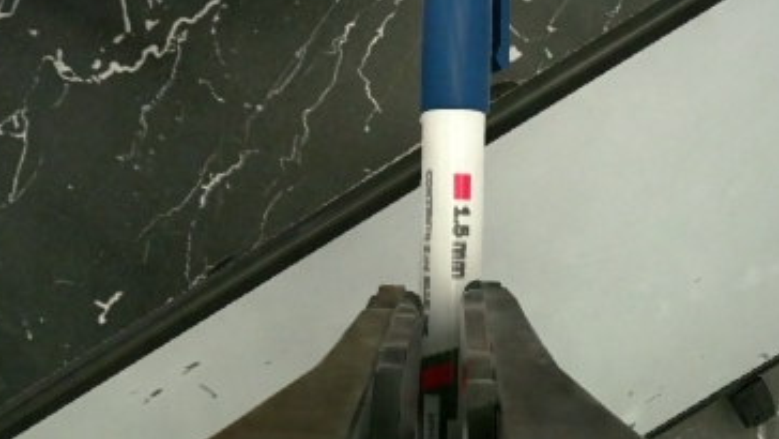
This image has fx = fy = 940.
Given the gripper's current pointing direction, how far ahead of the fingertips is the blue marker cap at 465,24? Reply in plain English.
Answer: The blue marker cap at 465,24 lies ahead of the gripper tips, along the gripper axis, by 33 millimetres.
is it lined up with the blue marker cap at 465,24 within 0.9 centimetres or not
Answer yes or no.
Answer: No.
